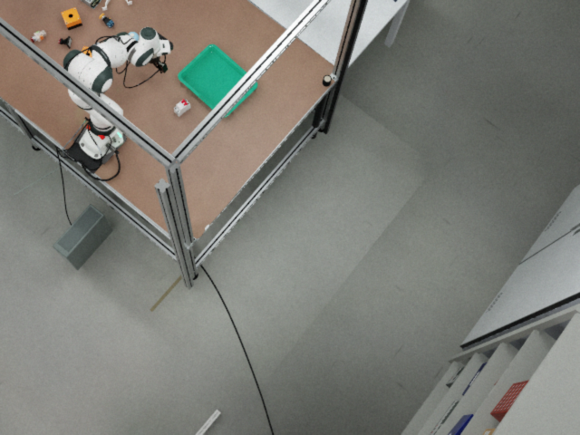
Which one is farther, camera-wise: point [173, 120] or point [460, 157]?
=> point [460, 157]
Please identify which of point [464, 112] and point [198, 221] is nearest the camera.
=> point [198, 221]
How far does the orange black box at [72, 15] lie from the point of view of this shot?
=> 4.33 metres
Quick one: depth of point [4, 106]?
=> 4.99 metres
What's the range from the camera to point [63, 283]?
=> 4.74 metres
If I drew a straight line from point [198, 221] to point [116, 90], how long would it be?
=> 0.79 metres
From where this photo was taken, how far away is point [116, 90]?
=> 4.25 metres
